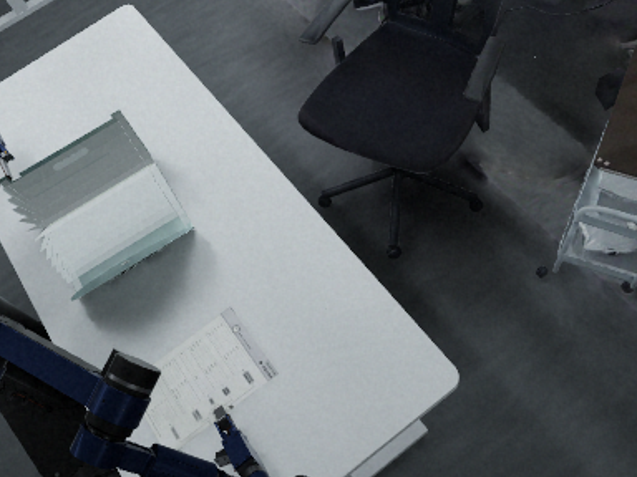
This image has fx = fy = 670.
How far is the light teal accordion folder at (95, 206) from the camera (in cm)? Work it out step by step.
True span: about 33.5 cm
Edge pixels: (61, 149), (132, 267)
Apparent span = sqrt((132 - 61)^2 + (267 - 149)^2) = 138 px
Distance = focal length * true span / apparent span = 670 * 33.5 / 138 = 162.6 cm
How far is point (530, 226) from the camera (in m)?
2.414
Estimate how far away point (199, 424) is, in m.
1.469
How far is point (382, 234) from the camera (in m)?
2.508
